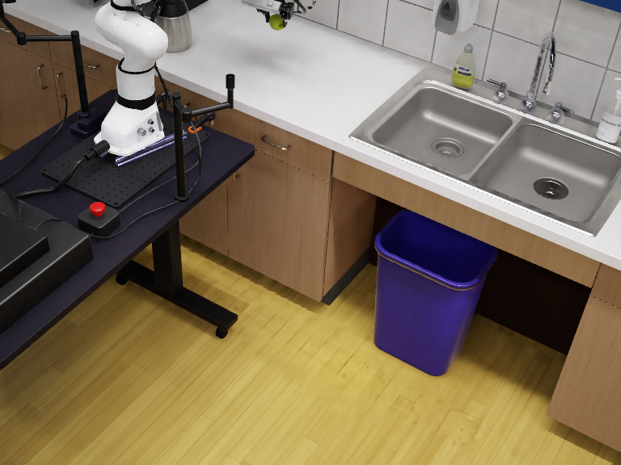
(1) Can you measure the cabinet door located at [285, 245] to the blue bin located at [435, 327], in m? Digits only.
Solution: 0.64
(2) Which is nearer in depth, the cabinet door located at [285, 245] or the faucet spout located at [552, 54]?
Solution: faucet spout
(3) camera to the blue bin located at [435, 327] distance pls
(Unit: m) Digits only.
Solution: 3.04
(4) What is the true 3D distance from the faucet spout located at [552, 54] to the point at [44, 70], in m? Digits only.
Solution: 2.00
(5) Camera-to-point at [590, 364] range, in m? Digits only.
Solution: 2.77
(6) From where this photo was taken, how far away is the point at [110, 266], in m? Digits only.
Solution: 2.36
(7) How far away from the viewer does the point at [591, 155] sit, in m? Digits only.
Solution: 2.90
